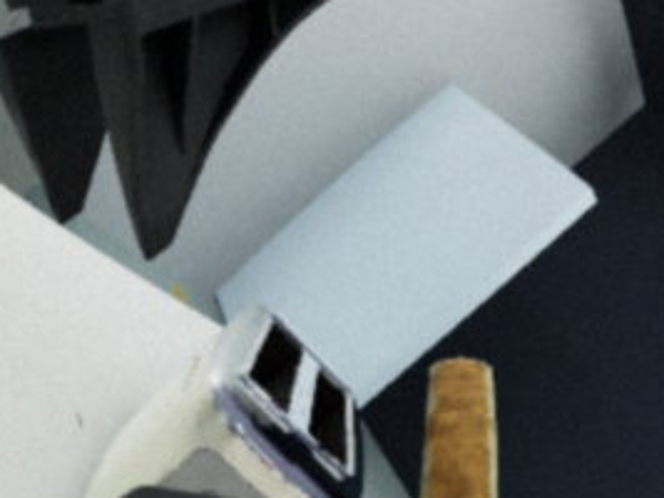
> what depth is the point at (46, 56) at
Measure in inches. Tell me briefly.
The depth of the point at (46, 56) is 7.8in.
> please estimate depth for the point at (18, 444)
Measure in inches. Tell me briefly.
The point at (18, 444) lies at roughly 15.4in from the camera.
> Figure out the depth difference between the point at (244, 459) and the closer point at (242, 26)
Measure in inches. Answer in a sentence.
Relative to the point at (242, 26), the point at (244, 459) is further back by 6.1in.
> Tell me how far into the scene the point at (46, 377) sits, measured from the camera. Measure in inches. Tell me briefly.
The point at (46, 377) sits 18.8in from the camera.
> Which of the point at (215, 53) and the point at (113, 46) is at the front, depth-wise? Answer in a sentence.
Measured from the camera, the closer of the point at (215, 53) and the point at (113, 46) is the point at (113, 46).
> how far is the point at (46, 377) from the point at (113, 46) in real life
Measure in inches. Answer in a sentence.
The distance of the point at (113, 46) from the point at (46, 377) is about 16.9in.
